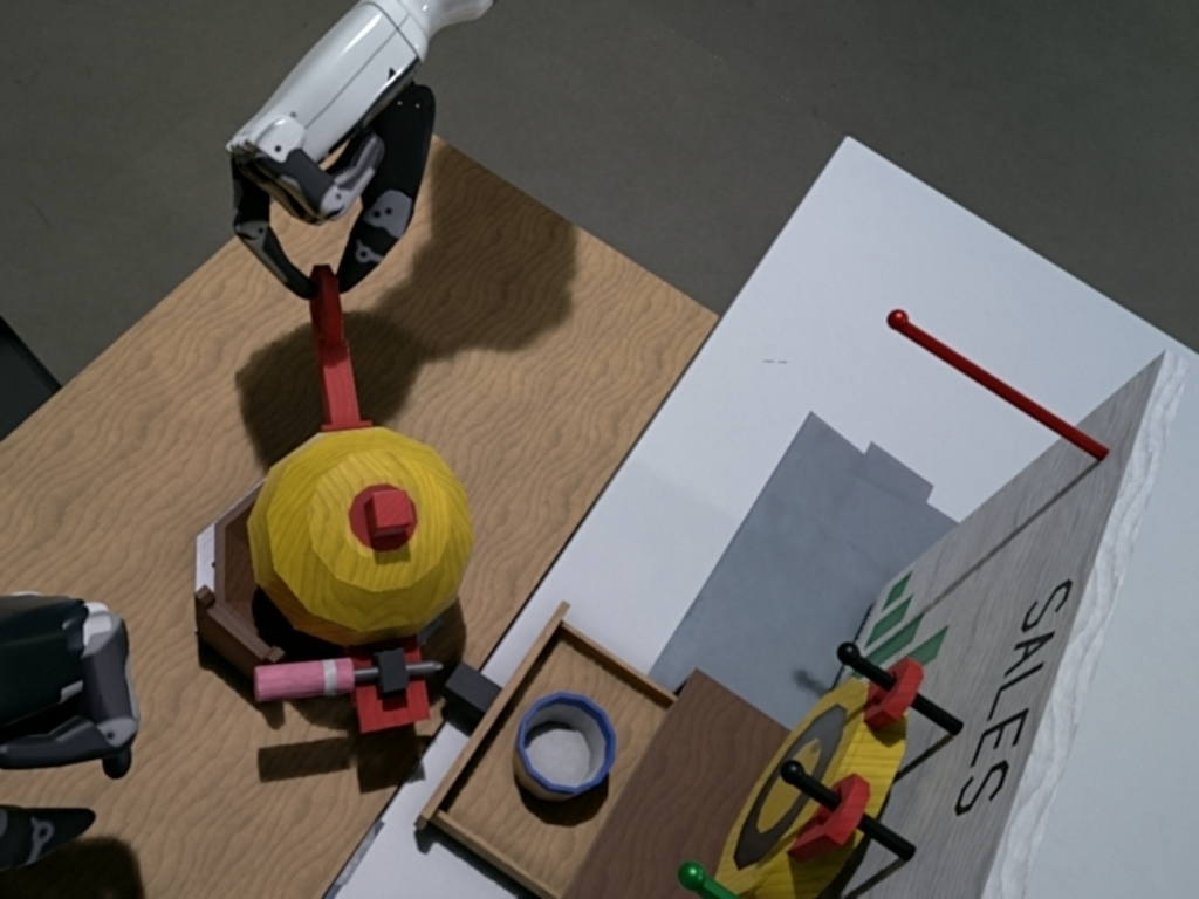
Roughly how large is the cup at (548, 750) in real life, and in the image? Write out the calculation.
Physical size ≈ 5.2 cm
Opposite edges: (513, 765), (611, 725)
Size in the image = √((611 - 513)² + (765 - 725)²) = 106 px
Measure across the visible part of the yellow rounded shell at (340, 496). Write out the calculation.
Physical size ≈ 9.6 cm
Opposite edges: (267, 478), (471, 529)
Size in the image = √((471 - 267)² + (529 - 478)²) = 210 px
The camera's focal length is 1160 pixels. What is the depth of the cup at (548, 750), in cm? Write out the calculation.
Distance = focal length × physical size / size in the image = 1160 × 5.2 / 106 = 56.9 cm
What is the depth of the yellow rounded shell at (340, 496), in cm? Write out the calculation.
Distance = focal length × physical size / size in the image = 1160 × 9.6 / 210 = 53.0 cm
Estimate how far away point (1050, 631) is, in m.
0.411
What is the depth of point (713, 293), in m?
1.815
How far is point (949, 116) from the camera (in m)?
2.203
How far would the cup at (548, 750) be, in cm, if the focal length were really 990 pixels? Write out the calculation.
Distance = focal length × physical size / size in the image = 990 × 5.2 / 106 = 48.6 cm
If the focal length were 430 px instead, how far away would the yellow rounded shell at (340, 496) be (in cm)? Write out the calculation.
Distance = focal length × physical size / size in the image = 430 × 9.6 / 210 = 19.7 cm
